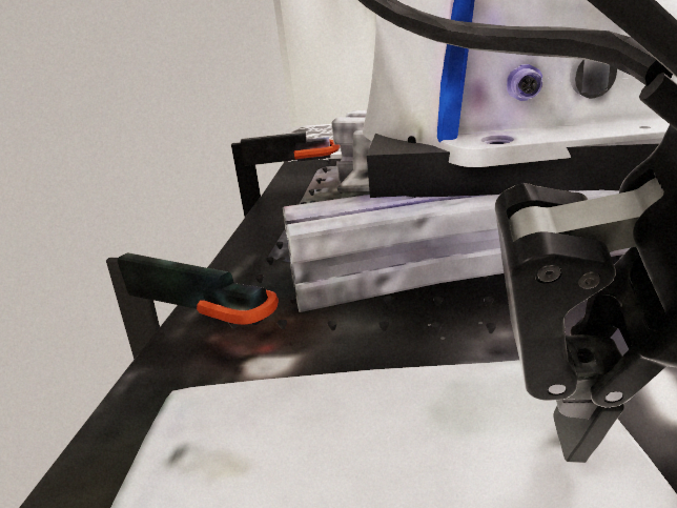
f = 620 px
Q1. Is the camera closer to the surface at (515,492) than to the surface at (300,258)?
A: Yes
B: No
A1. A

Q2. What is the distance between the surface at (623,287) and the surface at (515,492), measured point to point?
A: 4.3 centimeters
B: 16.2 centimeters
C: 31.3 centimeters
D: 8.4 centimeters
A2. D

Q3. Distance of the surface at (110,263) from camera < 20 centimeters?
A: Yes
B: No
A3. B

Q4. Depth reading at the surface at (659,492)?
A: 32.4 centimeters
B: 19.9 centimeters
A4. B

